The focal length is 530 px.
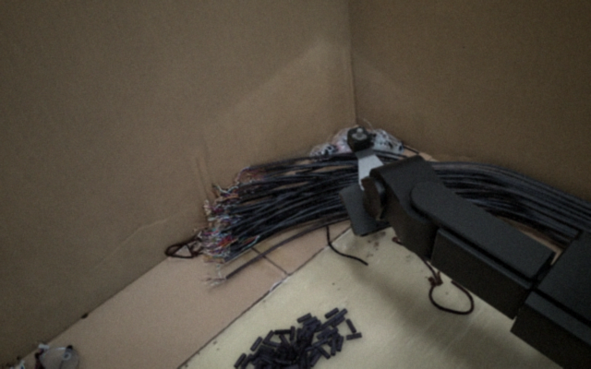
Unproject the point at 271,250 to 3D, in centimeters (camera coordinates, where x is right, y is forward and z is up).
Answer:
(-3.8, 81.3, -10.2)

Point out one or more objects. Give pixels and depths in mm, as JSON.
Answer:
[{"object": "thin dark cord", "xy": [433, 284], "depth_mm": 731}]

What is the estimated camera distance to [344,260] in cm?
79.1

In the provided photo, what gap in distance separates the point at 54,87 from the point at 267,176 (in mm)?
378

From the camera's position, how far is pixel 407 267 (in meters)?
0.766

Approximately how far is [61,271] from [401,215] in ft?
1.511

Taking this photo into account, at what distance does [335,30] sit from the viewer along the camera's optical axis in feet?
2.909

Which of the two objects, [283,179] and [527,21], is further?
[283,179]

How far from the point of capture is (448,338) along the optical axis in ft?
2.203

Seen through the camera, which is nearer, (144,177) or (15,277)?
(15,277)

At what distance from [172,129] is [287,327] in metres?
0.319

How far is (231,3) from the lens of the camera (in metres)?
0.723

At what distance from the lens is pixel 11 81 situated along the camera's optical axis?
22.42 inches

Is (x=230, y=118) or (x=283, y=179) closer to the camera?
(x=230, y=118)

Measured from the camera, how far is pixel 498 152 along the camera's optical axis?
820 millimetres

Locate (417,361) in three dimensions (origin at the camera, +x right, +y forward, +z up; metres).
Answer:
(0.152, 0.654, -0.220)

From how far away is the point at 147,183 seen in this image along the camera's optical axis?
750 millimetres

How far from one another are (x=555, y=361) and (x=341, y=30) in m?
0.610
